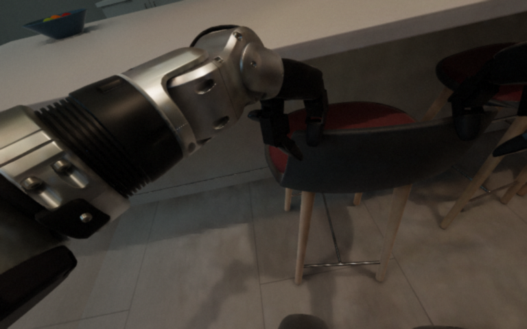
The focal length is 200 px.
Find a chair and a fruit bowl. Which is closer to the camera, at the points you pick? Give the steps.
Chair: pixel (353, 135), depth ≈ 28.3 cm
Fruit bowl: pixel (55, 25), depth ≈ 83.2 cm
Depths: 28.3 < 83.2
Closer: chair
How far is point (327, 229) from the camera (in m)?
1.005
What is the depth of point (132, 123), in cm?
9.4
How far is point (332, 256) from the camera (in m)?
0.921
